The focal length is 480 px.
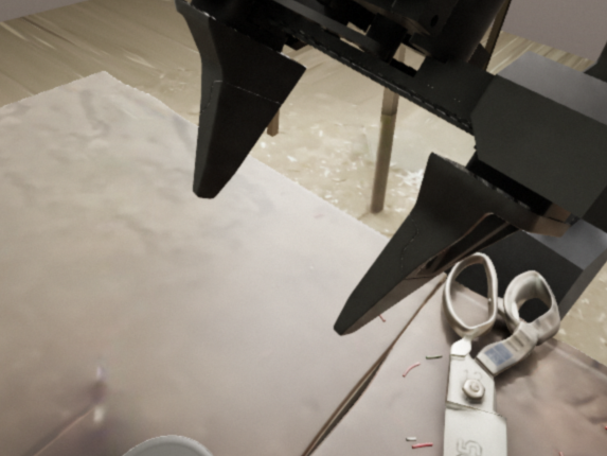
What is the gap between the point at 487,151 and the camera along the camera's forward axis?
11.2cm

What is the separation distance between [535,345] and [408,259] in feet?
0.94

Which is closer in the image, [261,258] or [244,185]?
[261,258]

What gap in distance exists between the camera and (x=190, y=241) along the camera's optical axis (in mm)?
436

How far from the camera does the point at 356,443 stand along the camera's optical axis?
323 mm

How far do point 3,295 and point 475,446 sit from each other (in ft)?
1.20

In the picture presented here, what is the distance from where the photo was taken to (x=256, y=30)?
195 millimetres

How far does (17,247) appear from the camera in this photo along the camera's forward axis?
414mm

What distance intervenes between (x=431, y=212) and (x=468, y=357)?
0.874ft

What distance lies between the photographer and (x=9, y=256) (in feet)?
1.33

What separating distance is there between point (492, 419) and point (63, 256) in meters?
0.36

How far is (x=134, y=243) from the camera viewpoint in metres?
0.43

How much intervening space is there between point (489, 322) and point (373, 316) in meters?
0.25

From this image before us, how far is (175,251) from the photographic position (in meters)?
0.43

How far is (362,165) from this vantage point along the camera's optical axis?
206.8cm

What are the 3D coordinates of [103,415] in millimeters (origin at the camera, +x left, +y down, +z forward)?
(133, 124, 319)

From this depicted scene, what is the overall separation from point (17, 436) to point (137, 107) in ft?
1.29

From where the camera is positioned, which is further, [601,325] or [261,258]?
[601,325]

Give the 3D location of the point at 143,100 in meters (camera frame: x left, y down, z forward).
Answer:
(0.198, -0.158, 0.595)

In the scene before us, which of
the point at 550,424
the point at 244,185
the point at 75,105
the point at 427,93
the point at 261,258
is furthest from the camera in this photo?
the point at 75,105

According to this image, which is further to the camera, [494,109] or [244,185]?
[244,185]

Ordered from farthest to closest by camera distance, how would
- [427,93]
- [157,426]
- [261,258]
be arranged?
[261,258], [157,426], [427,93]

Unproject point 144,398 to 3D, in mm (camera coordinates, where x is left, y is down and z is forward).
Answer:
(109, 117, 330)
